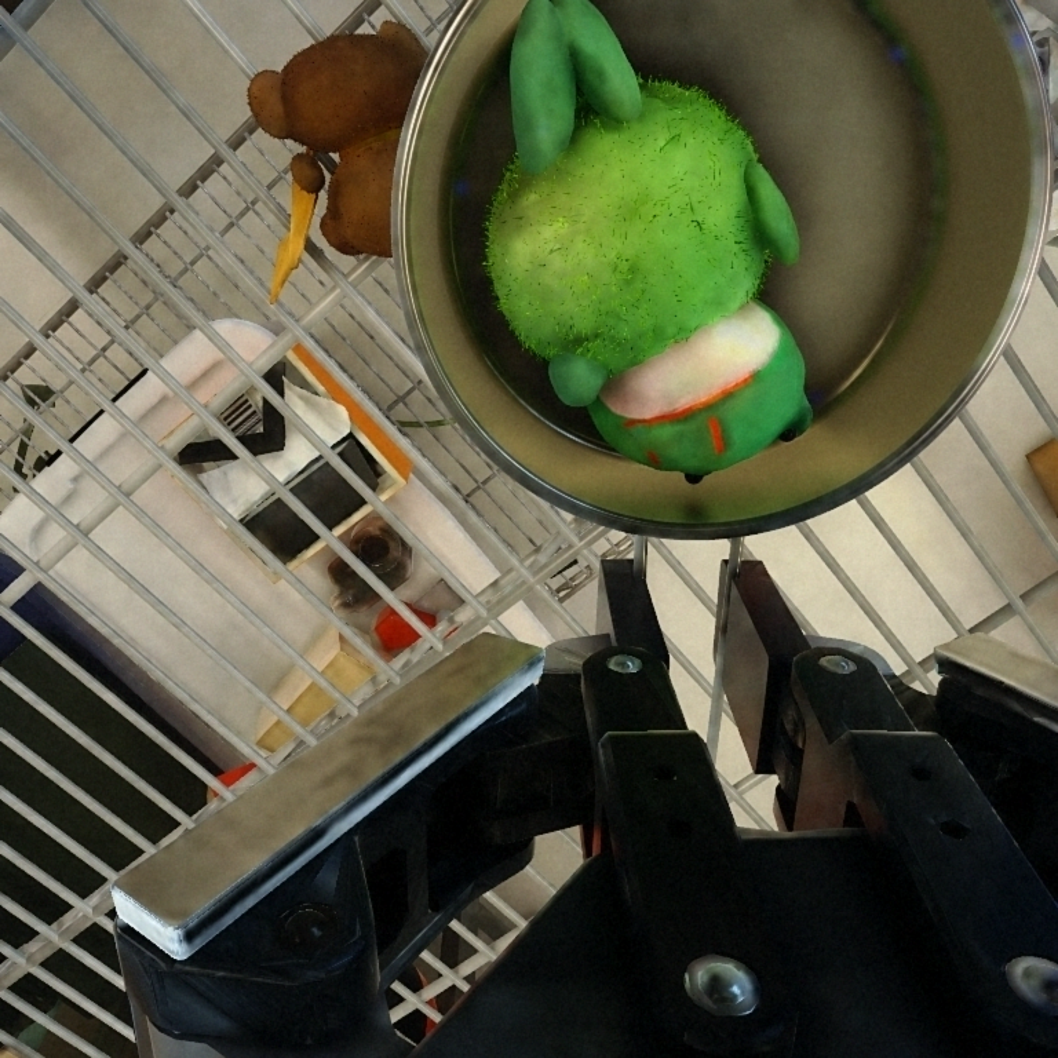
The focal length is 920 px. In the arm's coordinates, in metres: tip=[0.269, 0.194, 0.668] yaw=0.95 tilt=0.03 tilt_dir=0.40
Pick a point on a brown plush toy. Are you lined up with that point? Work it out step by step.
Brown plush toy: pixel (327, 80)
Where the gripper would land: (544, 260)
Offset right in the picture ≈ -0.075 m
Offset up in the picture ≈ 0.094 m
Picture right, in the arm's axes = (cos(yaw), sin(yaw)) = (cos(0.95), sin(0.95)) = (0.582, 0.813)
Picture up, in the arm's axes = (-sin(yaw), cos(yaw)) = (-0.813, 0.582)
Move = offset right × picture right + offset up × picture up = -0.075 × (0.582, 0.813) + 0.094 × (-0.813, 0.582) = (-0.120, -0.006) m
Goal = tip + move = (0.269, 0.194) + (-0.120, -0.006) = (0.149, 0.188) m
Distance to move = √((-0.120)² + (-0.006)²) = 0.120 m
Lined up (within 0.02 m)? 0.120 ≥ 0.02, so no
